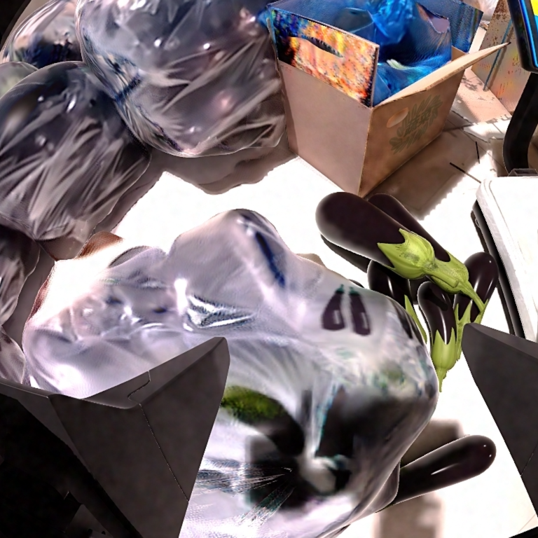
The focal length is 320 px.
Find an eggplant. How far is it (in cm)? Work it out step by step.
Position in the image: (341, 228)
Endpoints: (378, 262), (398, 222)
Apparent size = sqrt((398 - 378)**2 + (262 - 222)**2) = 45 px
Actual size ~ 6.0 cm
Distance = focal length * actual size / apparent size = 320 * 6.0 / 45 = 42.7 cm
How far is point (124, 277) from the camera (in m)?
0.34
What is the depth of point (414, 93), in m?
0.29
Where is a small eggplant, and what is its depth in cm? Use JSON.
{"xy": [438, 309], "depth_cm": 42.6}
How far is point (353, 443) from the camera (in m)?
0.21
